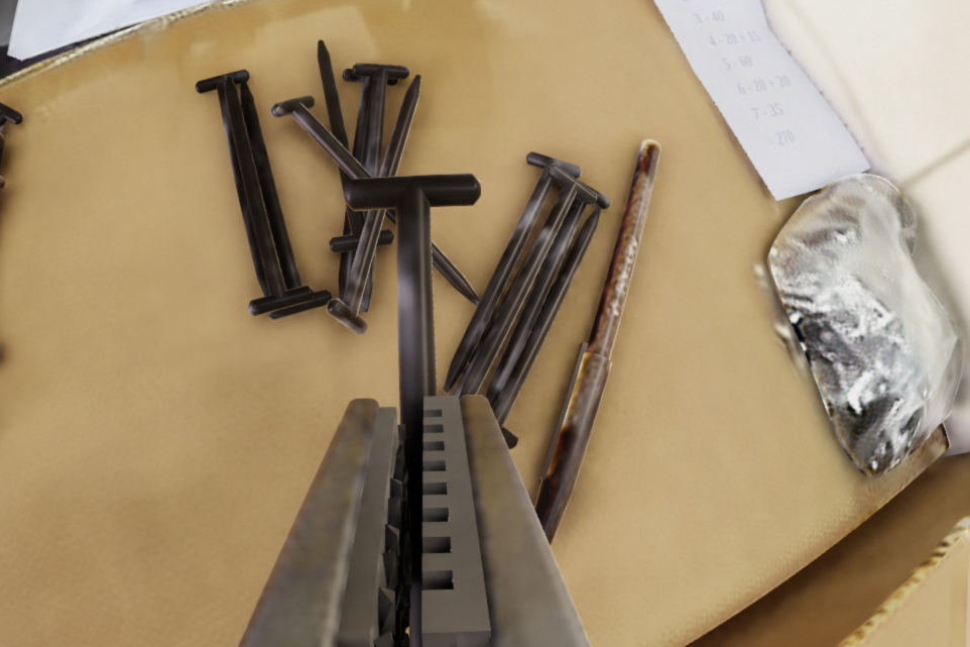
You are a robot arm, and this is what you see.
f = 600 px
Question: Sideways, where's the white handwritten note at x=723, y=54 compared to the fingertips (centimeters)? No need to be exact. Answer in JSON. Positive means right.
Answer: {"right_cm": 14}

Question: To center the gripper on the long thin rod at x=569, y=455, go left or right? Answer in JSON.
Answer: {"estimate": "right"}

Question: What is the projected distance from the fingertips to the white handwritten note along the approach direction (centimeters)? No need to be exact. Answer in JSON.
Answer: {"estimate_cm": 20}

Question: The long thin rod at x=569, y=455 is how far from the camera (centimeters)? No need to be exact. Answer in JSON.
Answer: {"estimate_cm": 17}

